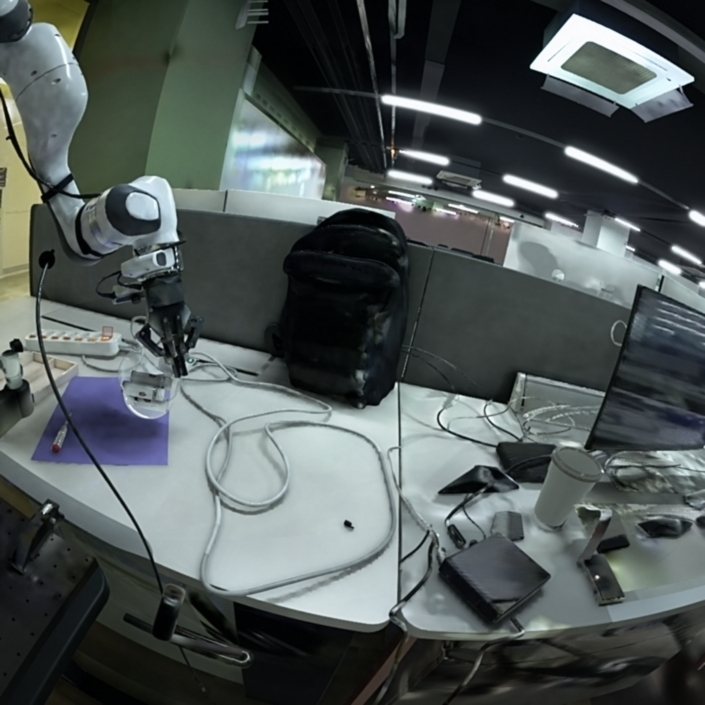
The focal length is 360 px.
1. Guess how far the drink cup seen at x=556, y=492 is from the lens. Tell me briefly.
Somewhere near 51 centimetres.
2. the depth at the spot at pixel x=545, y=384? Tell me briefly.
Looks like 100 centimetres.
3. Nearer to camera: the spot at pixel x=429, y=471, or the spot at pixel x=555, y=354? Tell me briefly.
The spot at pixel x=429, y=471.
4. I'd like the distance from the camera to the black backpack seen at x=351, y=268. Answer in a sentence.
I'd say 77 centimetres.
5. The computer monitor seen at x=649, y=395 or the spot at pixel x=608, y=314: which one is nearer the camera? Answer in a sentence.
Pretty sure it's the computer monitor seen at x=649, y=395.
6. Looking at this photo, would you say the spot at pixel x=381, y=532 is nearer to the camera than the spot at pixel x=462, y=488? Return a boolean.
true
